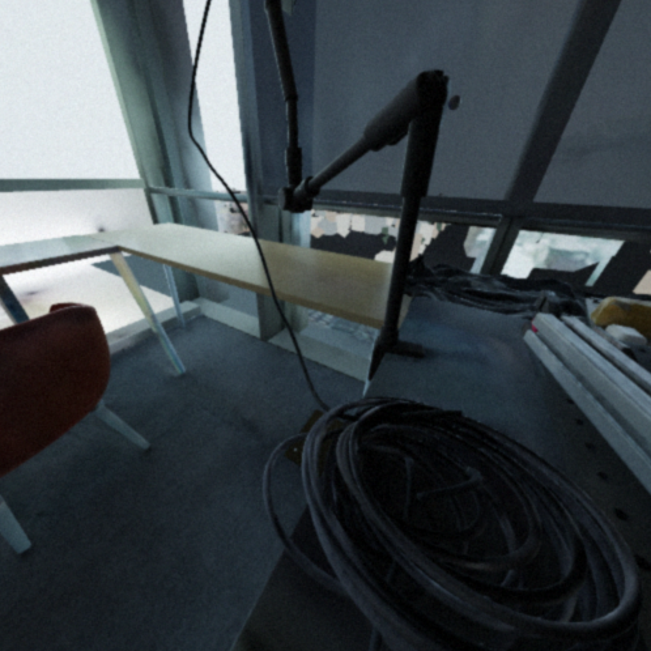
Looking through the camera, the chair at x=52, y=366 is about 64.2 cm away.
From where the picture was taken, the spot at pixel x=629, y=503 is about 16.9 cm away.
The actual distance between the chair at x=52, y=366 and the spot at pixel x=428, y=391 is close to 94.7 cm.
